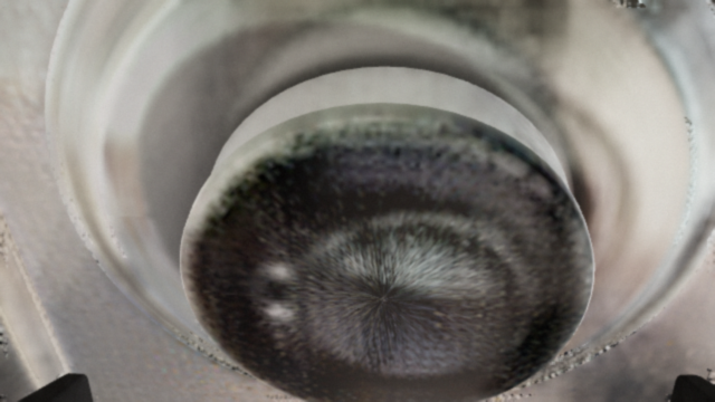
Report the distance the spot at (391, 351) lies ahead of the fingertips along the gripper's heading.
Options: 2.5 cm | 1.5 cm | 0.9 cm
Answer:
2.5 cm
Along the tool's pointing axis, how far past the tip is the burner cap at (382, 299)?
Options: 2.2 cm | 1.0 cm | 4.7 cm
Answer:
2.2 cm
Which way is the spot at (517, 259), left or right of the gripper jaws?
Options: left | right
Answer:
right
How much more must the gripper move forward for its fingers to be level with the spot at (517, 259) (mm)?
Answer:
20 mm
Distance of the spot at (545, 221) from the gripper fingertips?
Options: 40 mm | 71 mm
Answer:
40 mm
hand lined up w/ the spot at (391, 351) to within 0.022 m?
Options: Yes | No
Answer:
Yes
